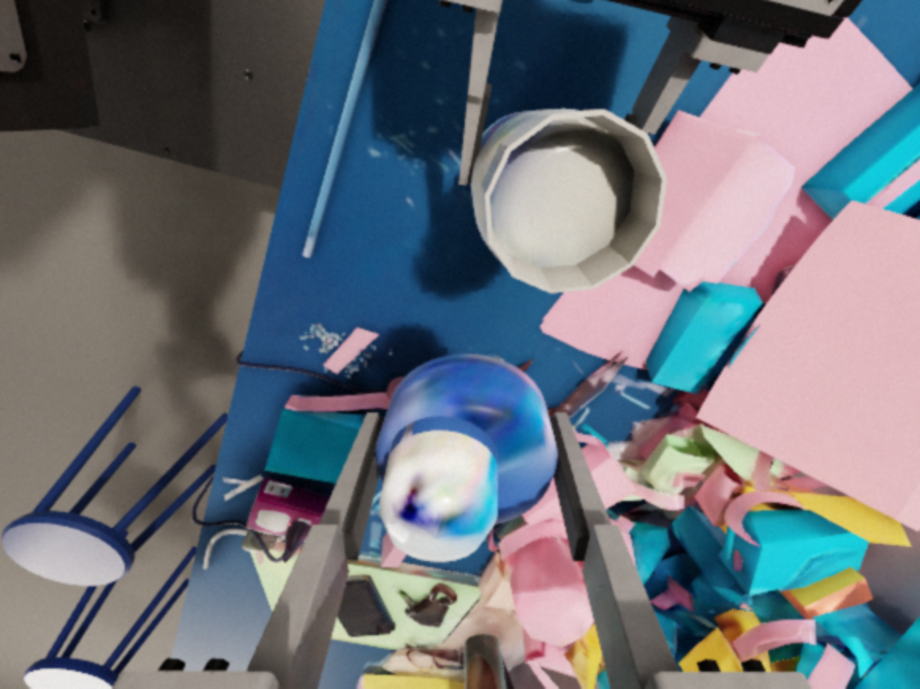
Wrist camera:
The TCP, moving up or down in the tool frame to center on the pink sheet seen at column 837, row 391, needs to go 3.7 in down.
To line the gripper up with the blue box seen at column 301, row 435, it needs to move 6.5 in left.
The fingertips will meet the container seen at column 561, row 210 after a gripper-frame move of 1.3 in right, 3.0 in up and 1.0 in forward.
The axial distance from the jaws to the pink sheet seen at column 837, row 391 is 5.4 in.
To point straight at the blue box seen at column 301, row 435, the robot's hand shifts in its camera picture down.
